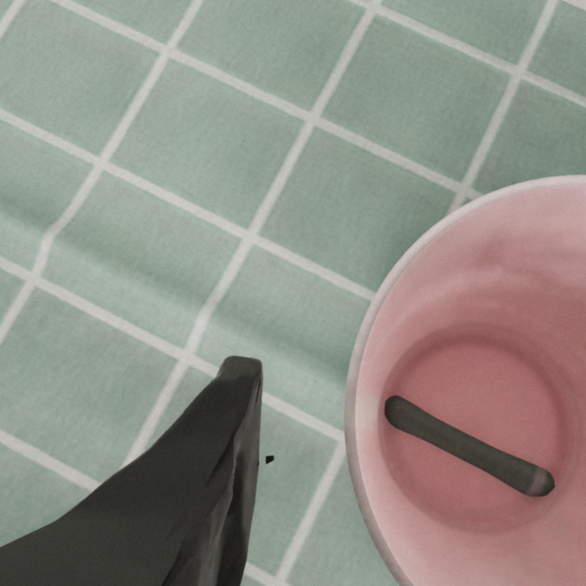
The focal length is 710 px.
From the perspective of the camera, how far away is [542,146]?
199 mm

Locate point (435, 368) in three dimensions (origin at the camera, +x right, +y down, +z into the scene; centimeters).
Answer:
(3.7, 2.0, 18.4)

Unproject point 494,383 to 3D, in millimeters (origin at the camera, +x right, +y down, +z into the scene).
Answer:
(52, 23, 183)

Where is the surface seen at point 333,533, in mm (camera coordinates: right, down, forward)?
(10, 60, 180)

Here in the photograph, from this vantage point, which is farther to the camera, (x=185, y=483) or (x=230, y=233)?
(x=230, y=233)

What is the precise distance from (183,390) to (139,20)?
0.358 ft

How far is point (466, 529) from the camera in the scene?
0.568ft

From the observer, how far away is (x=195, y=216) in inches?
7.75

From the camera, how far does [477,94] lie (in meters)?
0.202

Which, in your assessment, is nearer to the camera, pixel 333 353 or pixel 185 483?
pixel 185 483

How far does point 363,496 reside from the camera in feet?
0.333

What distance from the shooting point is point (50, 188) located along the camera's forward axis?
198 mm

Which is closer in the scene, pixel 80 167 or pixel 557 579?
pixel 557 579

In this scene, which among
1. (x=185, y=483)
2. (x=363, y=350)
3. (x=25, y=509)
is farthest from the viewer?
(x=25, y=509)

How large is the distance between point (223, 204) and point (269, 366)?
4.7cm

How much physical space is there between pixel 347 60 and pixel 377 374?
3.83 inches

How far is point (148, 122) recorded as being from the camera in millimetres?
202

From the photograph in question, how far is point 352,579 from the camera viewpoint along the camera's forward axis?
0.178m

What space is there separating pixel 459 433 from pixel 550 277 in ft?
0.167

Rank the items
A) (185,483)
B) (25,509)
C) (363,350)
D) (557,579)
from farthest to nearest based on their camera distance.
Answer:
(25,509) → (557,579) → (363,350) → (185,483)

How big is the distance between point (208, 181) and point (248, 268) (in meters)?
0.028

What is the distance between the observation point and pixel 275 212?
0.197 meters

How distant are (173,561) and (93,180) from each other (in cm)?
15.6
